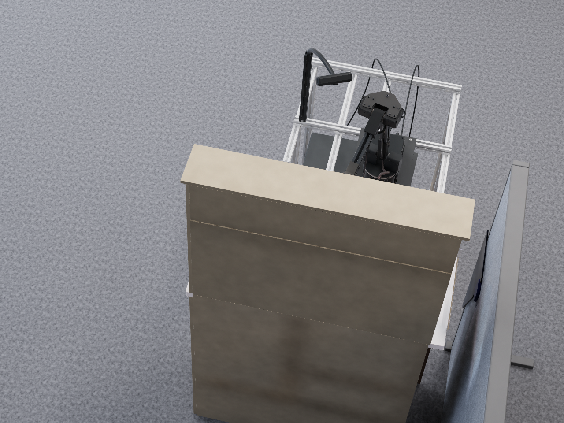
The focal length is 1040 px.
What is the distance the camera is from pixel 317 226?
230.8cm

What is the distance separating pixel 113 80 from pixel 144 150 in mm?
384

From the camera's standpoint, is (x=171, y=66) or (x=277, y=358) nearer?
(x=277, y=358)

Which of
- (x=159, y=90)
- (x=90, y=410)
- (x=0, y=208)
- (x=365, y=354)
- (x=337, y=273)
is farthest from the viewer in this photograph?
(x=159, y=90)

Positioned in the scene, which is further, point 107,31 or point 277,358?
point 107,31

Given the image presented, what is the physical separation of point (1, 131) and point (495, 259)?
6.632 feet

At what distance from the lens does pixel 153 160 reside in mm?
3746

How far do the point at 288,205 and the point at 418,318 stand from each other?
46.4cm

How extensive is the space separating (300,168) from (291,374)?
724mm

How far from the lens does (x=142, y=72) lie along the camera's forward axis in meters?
4.03

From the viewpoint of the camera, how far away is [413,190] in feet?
7.56

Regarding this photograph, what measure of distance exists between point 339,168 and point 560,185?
94.8cm

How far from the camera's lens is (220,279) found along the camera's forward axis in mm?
2544

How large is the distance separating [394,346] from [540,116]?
170.0 centimetres

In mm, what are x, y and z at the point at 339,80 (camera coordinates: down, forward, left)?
(-327, 2599, -143)

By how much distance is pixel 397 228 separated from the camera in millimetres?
2252

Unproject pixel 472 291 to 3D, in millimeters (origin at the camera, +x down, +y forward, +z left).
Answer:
(225, 2920, -534)

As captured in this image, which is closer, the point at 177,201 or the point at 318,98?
the point at 177,201

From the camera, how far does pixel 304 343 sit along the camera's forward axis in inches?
105.57

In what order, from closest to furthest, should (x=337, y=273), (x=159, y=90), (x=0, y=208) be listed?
(x=337, y=273) → (x=0, y=208) → (x=159, y=90)

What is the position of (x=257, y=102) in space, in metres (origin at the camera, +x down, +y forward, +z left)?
(-0.412, 3.953, 0.094)

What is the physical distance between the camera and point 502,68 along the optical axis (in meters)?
4.14

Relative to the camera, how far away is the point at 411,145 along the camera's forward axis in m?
2.97
